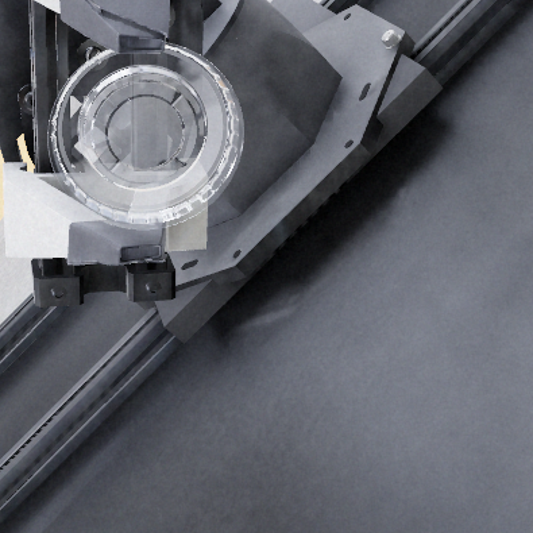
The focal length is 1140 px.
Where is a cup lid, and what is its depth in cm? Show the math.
Position in the image: (166, 167)
Endpoints: (48, 148), (244, 126)
Apparent span = sqrt((244 - 48)^2 + (148 - 126)^2) = 197 px
Real span: about 4.7 cm
Distance = focal length * real span / apparent span = 1140 * 4.7 / 197 = 27.2 cm
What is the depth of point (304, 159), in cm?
57.6
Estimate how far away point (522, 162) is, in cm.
50.4
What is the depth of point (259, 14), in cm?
57.8
